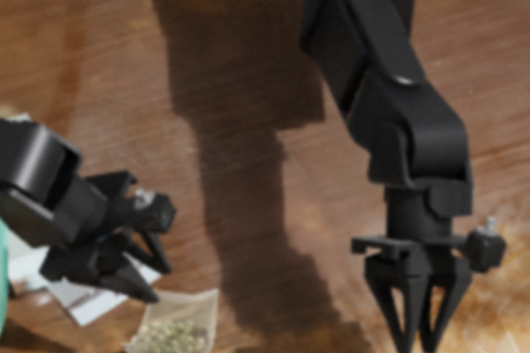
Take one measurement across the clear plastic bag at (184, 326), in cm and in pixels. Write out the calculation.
Real size ~ 6.6 cm
Endpoints: (140, 326), (215, 326)
Size in pixels = 215 - 140 = 75 px
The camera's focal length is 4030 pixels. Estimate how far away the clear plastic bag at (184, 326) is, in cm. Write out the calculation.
Depth = focal length * real size / size in pixels = 4030 * 6.6 / 75 = 354.6 cm
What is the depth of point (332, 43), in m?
3.54
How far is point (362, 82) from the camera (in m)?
3.47
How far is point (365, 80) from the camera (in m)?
3.46
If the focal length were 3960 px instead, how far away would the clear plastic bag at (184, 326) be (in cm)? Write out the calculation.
Depth = focal length * real size / size in pixels = 3960 * 6.6 / 75 = 348.5 cm
